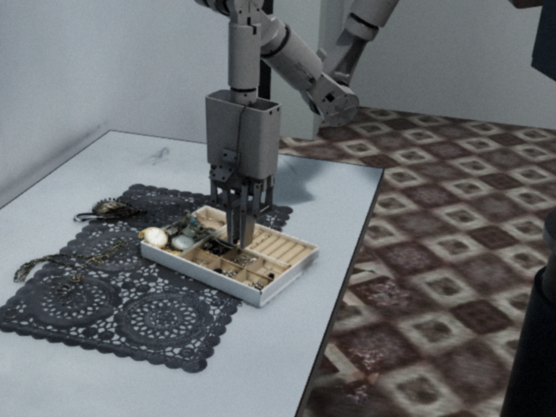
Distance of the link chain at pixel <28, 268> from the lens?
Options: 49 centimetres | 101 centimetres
101 centimetres
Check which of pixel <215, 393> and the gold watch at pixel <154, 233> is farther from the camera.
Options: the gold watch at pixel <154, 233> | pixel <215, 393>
the gold watch at pixel <154, 233>
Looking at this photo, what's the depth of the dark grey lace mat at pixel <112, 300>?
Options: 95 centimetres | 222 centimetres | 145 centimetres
95 centimetres
